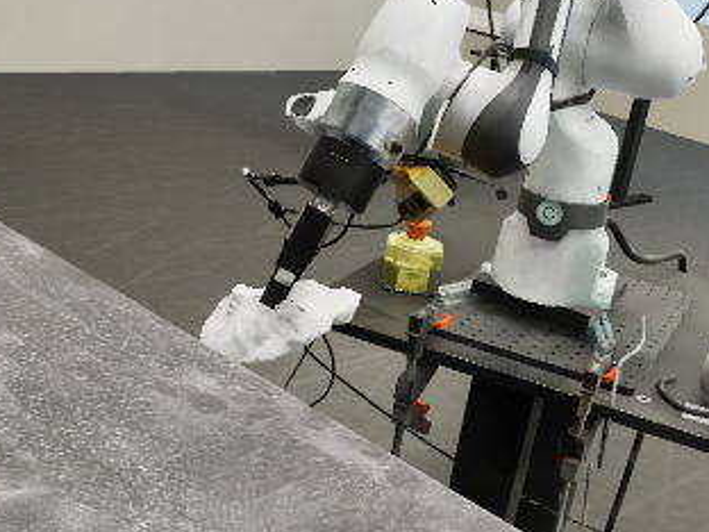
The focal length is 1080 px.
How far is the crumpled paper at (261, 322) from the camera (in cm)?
107.3
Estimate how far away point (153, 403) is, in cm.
86.1
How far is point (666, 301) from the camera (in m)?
1.667
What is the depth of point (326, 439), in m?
0.853
